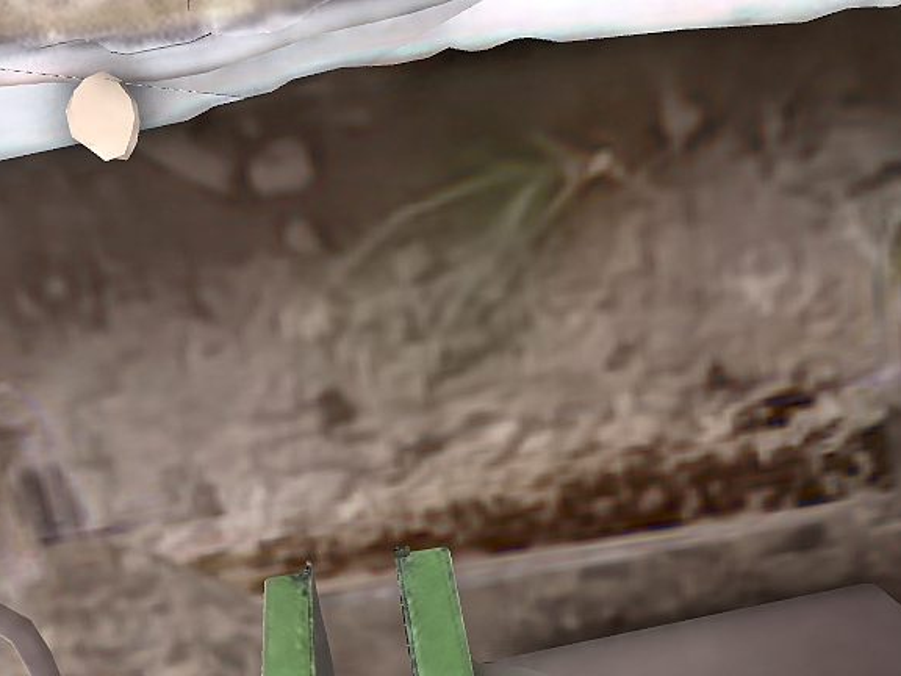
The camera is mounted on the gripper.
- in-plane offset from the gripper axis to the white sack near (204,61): 3 centimetres left / 7 centimetres up
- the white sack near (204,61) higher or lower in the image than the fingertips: higher
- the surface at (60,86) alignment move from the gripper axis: 6 centimetres left / 6 centimetres up
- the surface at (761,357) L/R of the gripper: right
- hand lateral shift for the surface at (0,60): 8 centimetres left
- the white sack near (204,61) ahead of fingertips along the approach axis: 13 centimetres
